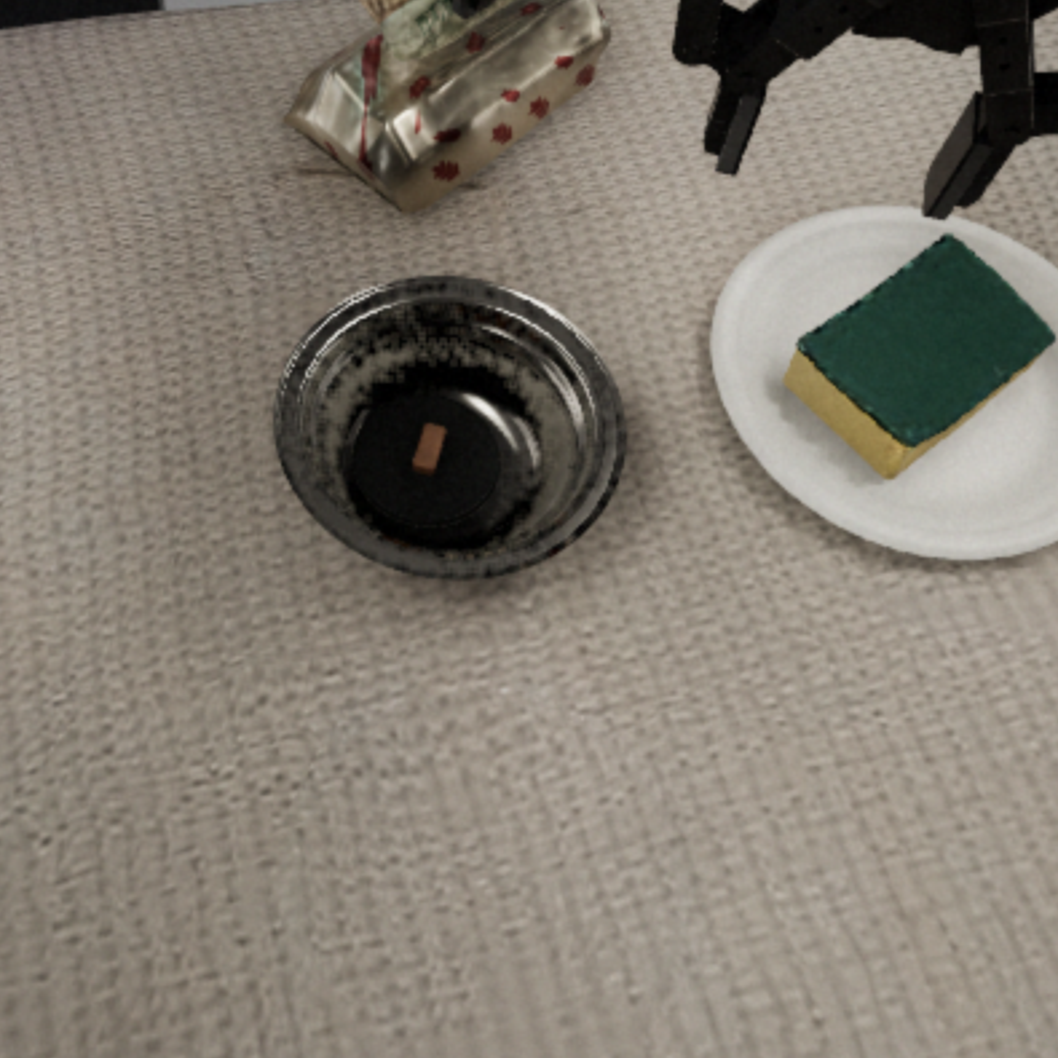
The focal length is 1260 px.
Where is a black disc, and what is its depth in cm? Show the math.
Location: (413, 480)
Edge pixels: (351, 460), (500, 460)
Size in the image = 500 - 351 = 149 px
Real size ≈ 5.9 cm
Distance from the camera = focal length · real size / size in the image = 1260 · 5.9 / 149 = 49.9 cm
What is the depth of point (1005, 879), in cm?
44.3
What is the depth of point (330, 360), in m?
0.492
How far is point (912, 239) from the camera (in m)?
0.568
